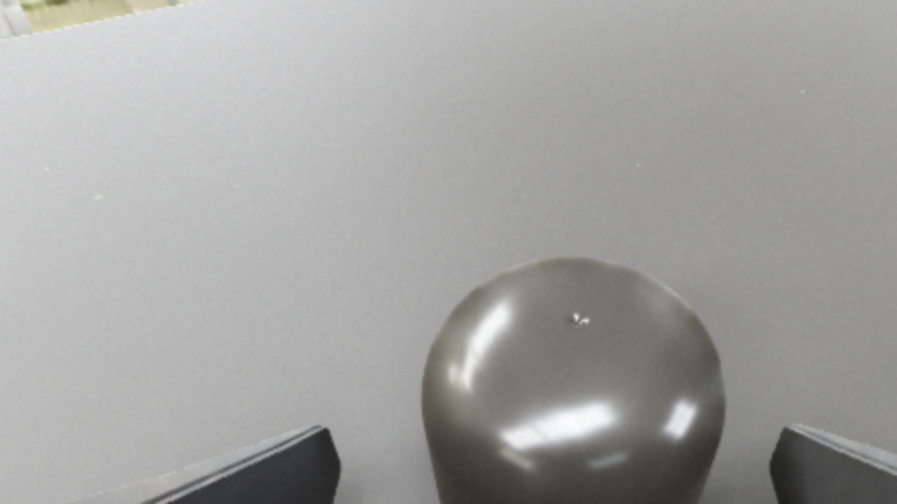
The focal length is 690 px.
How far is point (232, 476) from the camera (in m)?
0.079
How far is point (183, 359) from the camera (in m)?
0.167
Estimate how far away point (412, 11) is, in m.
0.292
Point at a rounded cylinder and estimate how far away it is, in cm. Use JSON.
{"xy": [607, 423], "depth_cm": 9.6}
